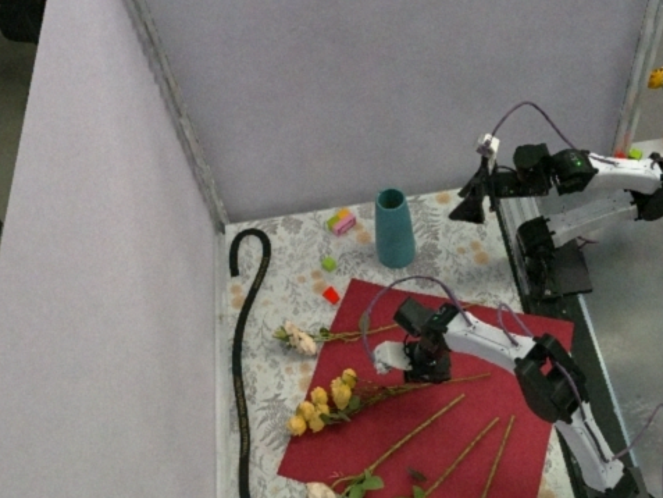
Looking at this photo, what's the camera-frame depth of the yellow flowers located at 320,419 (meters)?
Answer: 1.66 m
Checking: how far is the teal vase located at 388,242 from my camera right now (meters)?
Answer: 1.85 m
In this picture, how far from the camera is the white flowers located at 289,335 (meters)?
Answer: 1.78 m
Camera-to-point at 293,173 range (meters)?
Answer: 2.00 m
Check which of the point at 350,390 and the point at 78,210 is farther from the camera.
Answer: The point at 350,390
